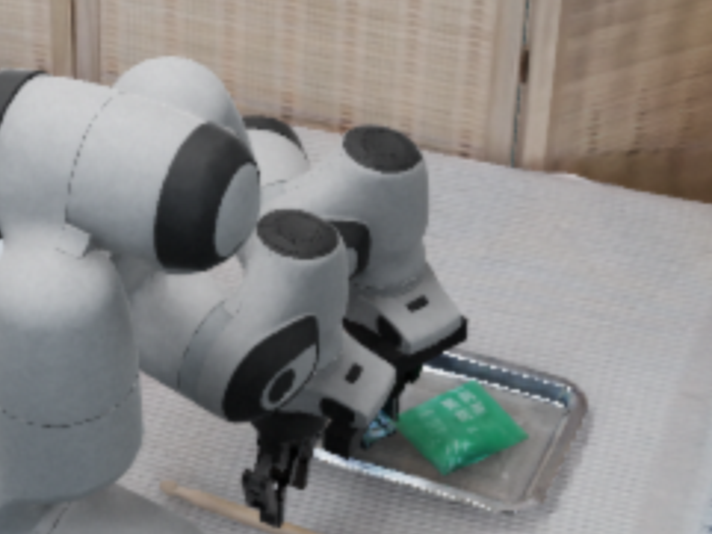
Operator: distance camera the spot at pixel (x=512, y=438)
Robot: 2.75 m.
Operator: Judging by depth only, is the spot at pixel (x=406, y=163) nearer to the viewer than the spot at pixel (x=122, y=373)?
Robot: No.
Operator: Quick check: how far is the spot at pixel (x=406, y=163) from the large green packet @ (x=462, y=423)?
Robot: 0.36 m.
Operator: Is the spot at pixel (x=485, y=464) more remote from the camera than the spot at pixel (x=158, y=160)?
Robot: Yes.
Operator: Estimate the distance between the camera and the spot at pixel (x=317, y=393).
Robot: 2.43 m.
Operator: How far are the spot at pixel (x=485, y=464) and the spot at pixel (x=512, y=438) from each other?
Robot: 0.04 m.
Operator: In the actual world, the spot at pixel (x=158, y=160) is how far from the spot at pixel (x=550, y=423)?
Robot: 0.92 m.
